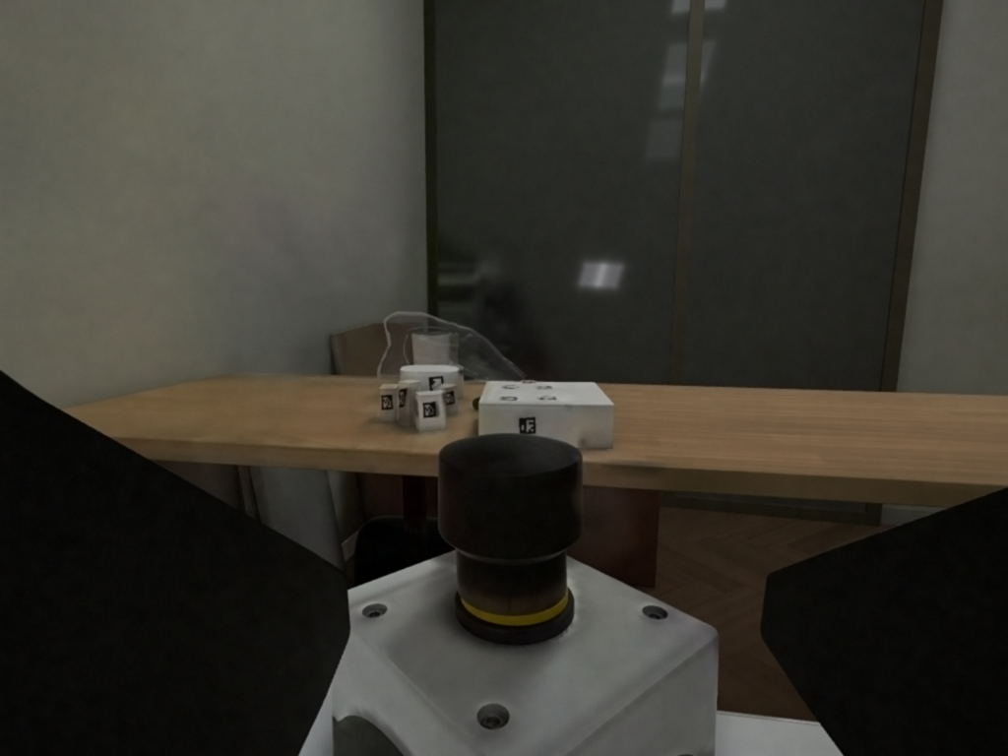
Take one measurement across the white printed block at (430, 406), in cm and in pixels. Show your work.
True span ≈ 5.3 cm
Opposite edges: (430, 390), (431, 429)
Span in the image = sqrt((431 - 430)^2 + (429 - 390)^2) = 39 px
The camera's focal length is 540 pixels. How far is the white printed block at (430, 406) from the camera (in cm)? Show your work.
Depth = focal length * true span / span in the image = 540 * 5.3 / 39 = 73.4 cm
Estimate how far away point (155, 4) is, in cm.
101.6
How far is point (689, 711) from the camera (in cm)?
13.0
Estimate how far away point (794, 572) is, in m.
0.08
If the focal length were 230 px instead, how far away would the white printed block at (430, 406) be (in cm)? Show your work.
Depth = focal length * true span / span in the image = 230 * 5.3 / 39 = 31.3 cm
